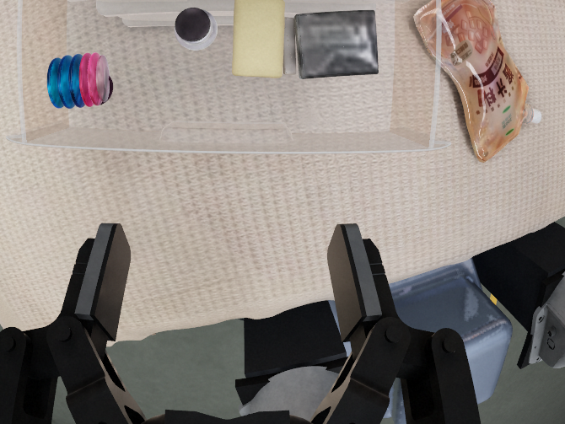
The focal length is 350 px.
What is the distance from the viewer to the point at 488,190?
1.224ft

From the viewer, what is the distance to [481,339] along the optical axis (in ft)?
1.464

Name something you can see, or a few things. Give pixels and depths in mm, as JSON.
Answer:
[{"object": "brown pouch", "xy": [476, 86], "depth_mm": 306}, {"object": "yellow sponge", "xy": [268, 19], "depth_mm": 151}]

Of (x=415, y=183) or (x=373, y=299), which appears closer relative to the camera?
(x=373, y=299)

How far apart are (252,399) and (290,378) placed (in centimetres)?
7.2

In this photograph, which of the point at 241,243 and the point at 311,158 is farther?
the point at 241,243

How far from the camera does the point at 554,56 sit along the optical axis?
321 millimetres

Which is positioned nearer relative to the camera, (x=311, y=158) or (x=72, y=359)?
(x=72, y=359)

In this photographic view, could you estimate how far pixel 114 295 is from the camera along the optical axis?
10.4 centimetres

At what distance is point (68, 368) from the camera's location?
2.87 inches

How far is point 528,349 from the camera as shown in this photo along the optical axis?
49.6cm

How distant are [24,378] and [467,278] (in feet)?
2.165

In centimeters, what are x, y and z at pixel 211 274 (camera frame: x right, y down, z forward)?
(-7.7, 6.9, 36.8)

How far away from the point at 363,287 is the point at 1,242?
43.1 centimetres

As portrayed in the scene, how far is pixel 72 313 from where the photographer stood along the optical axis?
8.8 centimetres

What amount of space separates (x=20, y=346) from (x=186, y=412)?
51 millimetres

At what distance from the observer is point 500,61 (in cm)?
30.2

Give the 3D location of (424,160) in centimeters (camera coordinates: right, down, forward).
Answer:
(15.4, -5.2, 34.8)
